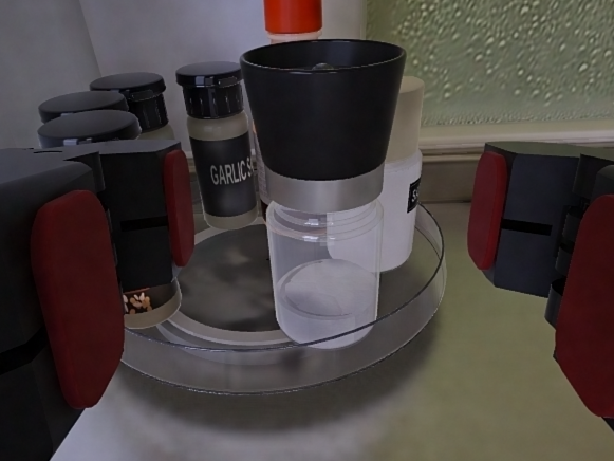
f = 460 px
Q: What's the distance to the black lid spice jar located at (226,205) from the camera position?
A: Around 30.9 centimeters.
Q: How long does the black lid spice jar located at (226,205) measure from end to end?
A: Best guess, 7.3 centimeters.
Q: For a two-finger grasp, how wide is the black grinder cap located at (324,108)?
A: Probably around 5.1 centimeters.
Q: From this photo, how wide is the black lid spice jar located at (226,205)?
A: Around 3.8 centimeters across.
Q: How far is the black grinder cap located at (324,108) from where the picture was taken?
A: 15.2 centimeters or so.
